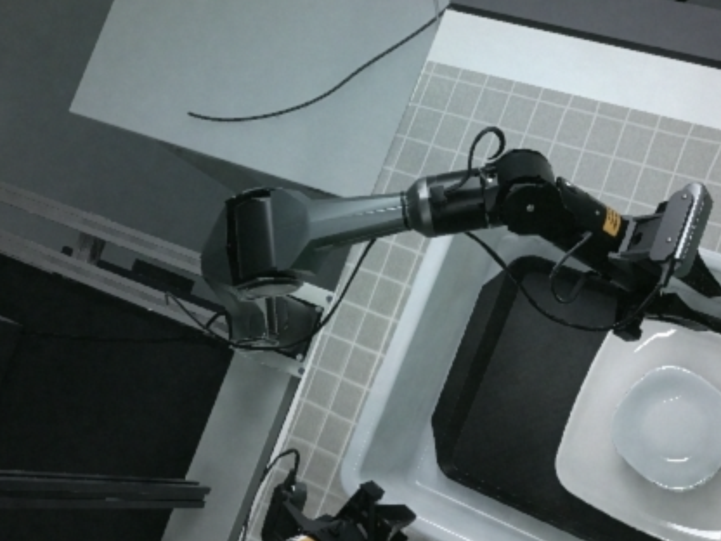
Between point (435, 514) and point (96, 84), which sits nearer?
point (435, 514)

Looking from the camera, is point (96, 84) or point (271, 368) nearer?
point (271, 368)

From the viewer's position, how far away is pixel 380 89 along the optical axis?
60.82 inches

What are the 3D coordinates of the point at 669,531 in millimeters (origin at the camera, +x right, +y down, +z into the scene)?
(345, 291, 1124)

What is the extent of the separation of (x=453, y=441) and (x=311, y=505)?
0.690 feet

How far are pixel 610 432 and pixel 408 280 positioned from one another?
0.34m

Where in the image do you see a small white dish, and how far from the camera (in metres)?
(657, 432), 1.145 metres

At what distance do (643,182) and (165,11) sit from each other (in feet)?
2.91

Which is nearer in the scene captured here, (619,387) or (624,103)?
(619,387)

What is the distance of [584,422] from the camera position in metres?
1.18

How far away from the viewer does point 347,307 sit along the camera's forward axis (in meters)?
1.34

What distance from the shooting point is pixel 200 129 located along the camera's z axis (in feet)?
5.38

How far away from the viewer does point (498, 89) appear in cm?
133.9

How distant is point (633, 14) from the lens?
130.0 centimetres

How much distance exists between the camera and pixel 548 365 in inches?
48.17

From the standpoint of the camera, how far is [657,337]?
46.29 inches

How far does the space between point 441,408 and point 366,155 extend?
1.492ft

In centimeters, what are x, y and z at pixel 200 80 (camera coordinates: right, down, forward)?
(-26.2, -31.0, 166.1)
